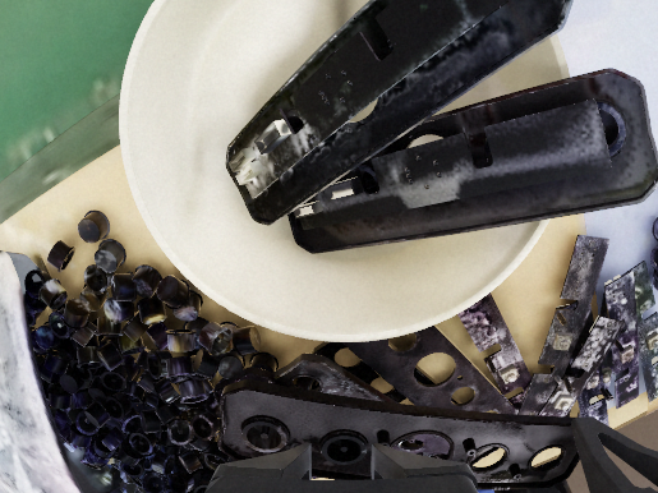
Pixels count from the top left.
What depth does the camera see the long black slab at (524, 153) at (centimeters)? No need to be exact. Spell it out.

fifteen centimetres

What depth does the camera see the surface at (337, 236) at (centimeters)? No need to be exact. Spell it out.

twenty-three centimetres

What depth does the camera see the surface at (320, 1) at (centimeters)? No need to be exact. Spell it out.

twenty-one centimetres

What depth does the camera see the surface at (408, 424) at (centimeters)? No need to be exact. Spell it out.

eighteen centimetres

What depth does the camera see the surface at (9, 446) at (centimeters)? No need to be exact. Spell it out.

twenty-three centimetres

What depth does the camera see the surface at (552, 152) at (centimeters)? No need to be exact. Spell it out.

fourteen centimetres

How far would I have to move to get from the long black slab at (524, 153) to the surface at (53, 150) in a straight line (centimeters)? No need to be exact. Spell it out.

twenty-seven centimetres

Which is nearer to us in this shot, the surface at (193, 213) or the surface at (53, 150)?

the surface at (193, 213)

